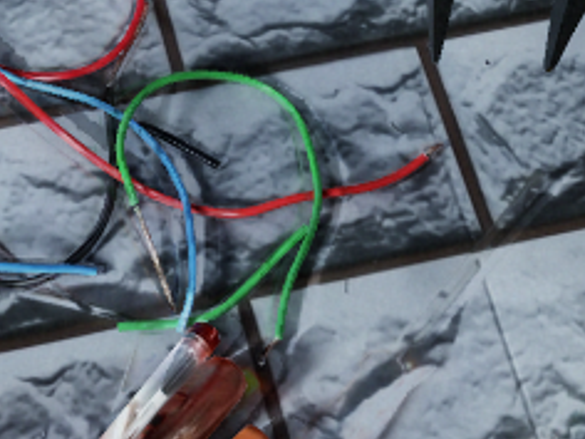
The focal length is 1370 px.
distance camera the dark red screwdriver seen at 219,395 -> 482 mm
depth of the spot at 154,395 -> 487 mm
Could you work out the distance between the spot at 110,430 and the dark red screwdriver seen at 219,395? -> 41 mm
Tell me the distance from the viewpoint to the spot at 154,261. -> 515 mm
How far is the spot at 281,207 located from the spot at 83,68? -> 98 mm
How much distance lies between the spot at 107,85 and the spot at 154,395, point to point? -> 134 mm
